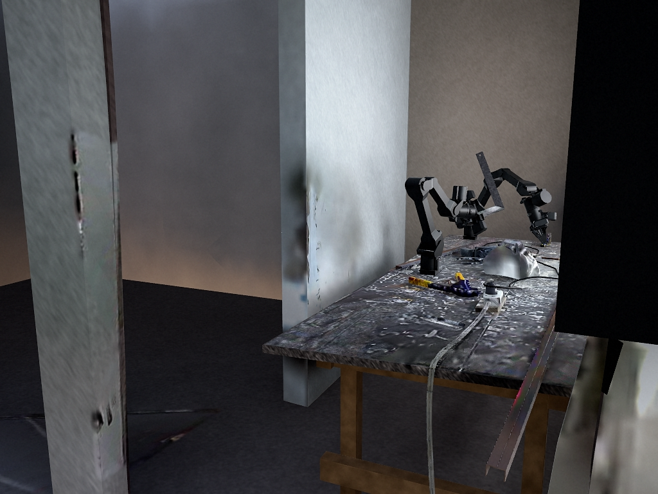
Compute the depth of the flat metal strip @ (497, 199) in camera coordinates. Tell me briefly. It's about 8.0 feet away.
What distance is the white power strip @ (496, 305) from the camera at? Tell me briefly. Its depth is about 5.8 feet.
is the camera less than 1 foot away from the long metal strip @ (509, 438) no
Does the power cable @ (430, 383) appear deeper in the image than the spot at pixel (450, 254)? no
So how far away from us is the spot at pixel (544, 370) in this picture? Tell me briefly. The depth is 4.2 feet.
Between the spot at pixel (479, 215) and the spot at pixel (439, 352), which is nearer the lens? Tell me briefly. the spot at pixel (439, 352)
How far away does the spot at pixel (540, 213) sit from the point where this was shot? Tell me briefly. About 8.2 feet from the camera.
